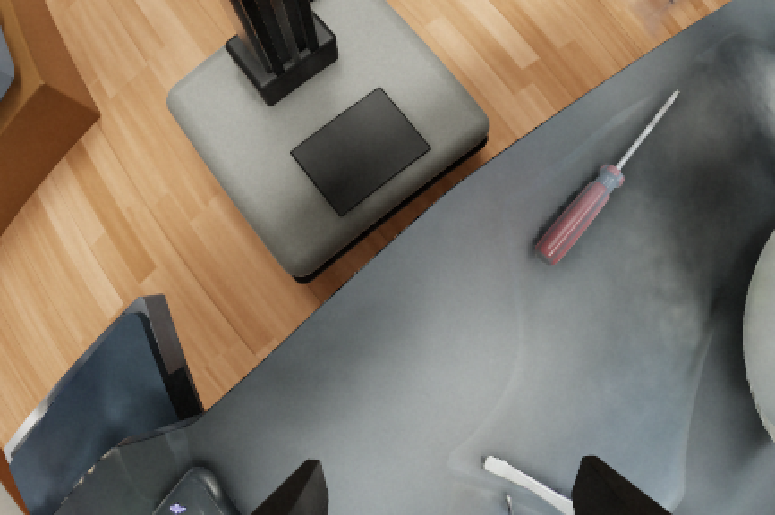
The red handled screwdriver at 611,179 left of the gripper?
no

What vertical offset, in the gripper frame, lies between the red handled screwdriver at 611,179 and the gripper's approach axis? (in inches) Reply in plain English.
Seen from the wrist camera, the red handled screwdriver at 611,179 sits off the gripper axis vertically, at 1.7 inches up.

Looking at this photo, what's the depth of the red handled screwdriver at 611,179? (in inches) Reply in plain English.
The red handled screwdriver at 611,179 lies at roughly 8.0 inches from the camera.

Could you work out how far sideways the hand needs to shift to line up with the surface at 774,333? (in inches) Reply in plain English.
Lining my fingers up with the surface at 774,333 takes a sideways move of 7.0 inches to the right.

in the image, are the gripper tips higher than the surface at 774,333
No.

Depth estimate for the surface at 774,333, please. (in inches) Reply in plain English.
Measured from the camera, the surface at 774,333 is 7.2 inches away.

